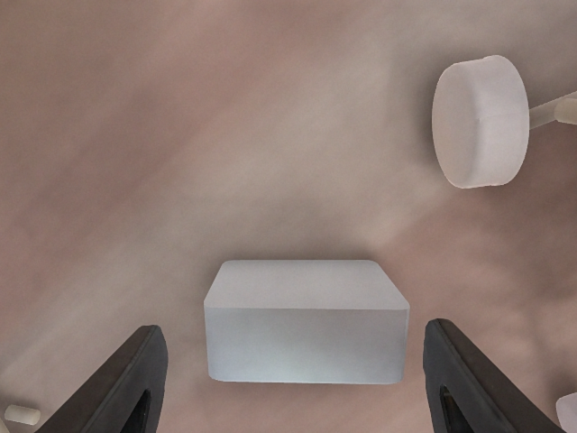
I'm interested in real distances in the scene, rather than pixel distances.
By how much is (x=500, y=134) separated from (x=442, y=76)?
0.024m

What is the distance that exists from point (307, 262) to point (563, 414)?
0.336 feet

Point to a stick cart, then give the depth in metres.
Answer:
(480, 90), 0.083 metres

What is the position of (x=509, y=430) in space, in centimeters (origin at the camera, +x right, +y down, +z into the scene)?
(3.7, 3.5, 6.4)

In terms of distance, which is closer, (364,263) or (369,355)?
(369,355)

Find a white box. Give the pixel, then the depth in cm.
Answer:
(291,321), 9.5 cm

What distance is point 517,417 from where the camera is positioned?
6.7cm

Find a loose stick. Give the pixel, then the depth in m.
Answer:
(32, 413), 0.137 m

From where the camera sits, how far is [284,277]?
111mm

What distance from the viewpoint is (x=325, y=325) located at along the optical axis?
95 millimetres

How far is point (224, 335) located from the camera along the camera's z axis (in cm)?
9.7

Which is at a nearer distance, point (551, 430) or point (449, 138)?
point (551, 430)

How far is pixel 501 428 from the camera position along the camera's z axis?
0.066 m

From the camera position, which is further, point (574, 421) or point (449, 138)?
point (574, 421)

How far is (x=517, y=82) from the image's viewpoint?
0.082 m

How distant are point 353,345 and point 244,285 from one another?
33 mm

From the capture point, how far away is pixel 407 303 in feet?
0.316

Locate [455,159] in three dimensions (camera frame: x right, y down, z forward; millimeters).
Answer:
(42, -14, 97)

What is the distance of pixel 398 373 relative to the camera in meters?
0.099

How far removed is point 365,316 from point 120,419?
5.7cm
